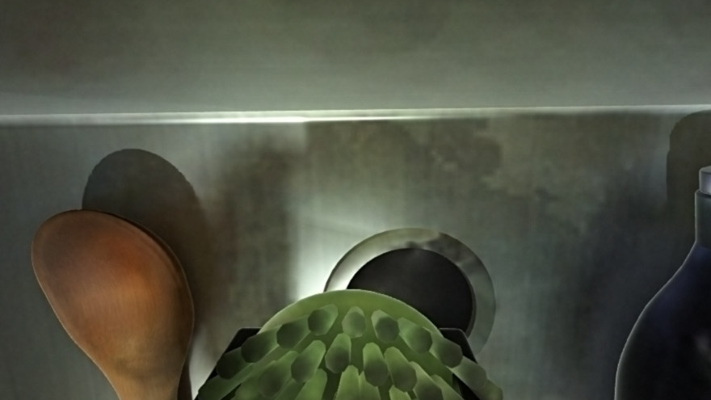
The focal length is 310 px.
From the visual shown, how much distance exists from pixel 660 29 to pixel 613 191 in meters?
0.148

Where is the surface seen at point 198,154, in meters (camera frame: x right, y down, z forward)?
(-0.082, -0.024, 0.164)

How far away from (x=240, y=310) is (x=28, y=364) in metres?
0.130

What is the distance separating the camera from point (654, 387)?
14.5 centimetres

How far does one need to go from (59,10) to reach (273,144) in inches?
4.65

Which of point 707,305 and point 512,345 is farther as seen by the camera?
point 512,345

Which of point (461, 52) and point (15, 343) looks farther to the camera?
point (15, 343)

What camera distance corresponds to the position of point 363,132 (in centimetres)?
15.9

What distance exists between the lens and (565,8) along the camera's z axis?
4.2 centimetres

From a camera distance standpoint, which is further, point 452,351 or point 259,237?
point 259,237

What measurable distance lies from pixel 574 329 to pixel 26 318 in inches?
12.63

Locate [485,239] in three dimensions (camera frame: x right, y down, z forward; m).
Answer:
(0.074, 0.022, 0.171)

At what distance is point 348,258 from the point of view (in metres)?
0.174

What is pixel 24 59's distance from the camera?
0.066 meters

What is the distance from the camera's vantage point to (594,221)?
0.548 ft

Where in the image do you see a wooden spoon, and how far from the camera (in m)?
(76,258), 0.152 m

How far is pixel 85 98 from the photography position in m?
0.111

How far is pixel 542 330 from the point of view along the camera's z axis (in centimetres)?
18.1
